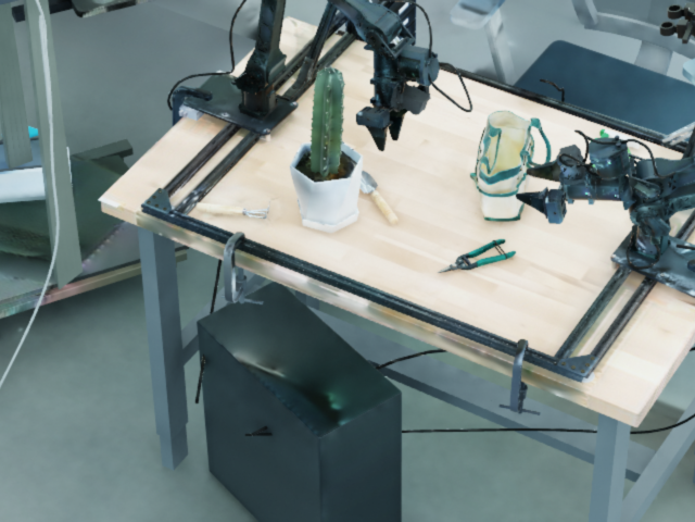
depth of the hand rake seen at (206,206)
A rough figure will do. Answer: Seen from the camera, the hand rake seen at (206,206) lies at a depth of 15 feet.
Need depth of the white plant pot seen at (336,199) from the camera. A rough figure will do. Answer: The distance from the camera to the white plant pot seen at (336,199) is 14 feet.
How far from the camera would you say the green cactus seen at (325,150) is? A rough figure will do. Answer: The scene depth at the green cactus seen at (325,150) is 14 feet.
